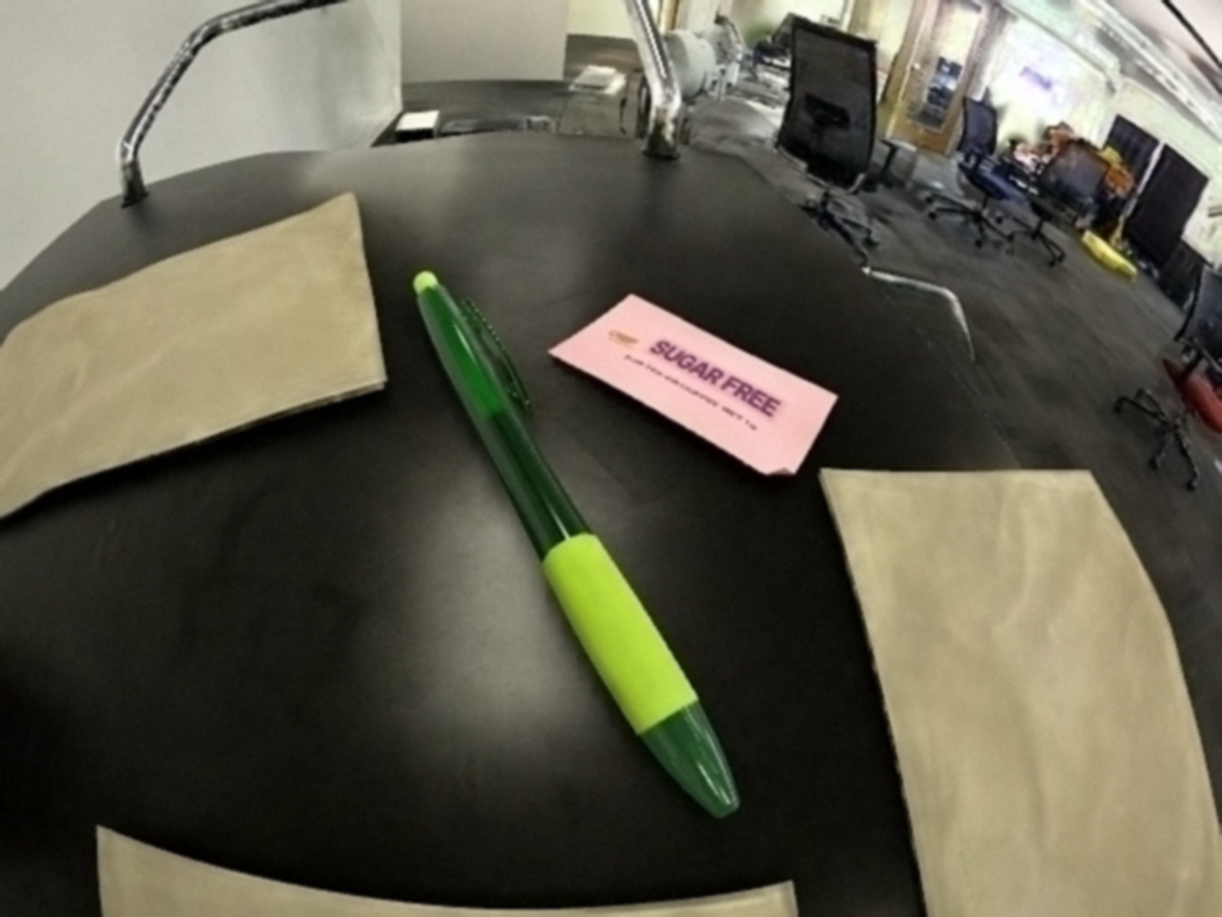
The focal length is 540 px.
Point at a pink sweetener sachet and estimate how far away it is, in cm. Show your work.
Position in the image: (676, 354)
Edge pixels: (586, 328), (813, 441)
Size in the image = sqrt((813 - 586)^2 + (441 - 328)^2) = 254 px
Real size ≈ 6.1 cm
Depth = focal length * real size / size in the image = 540 * 6.1 / 254 = 13.0 cm
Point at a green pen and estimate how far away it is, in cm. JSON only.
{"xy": [632, 675], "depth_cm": 7.2}
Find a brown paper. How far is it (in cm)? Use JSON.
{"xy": [308, 318], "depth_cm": 12.6}
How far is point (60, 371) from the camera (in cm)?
10.7
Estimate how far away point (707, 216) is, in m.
0.189
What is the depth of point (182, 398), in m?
0.104
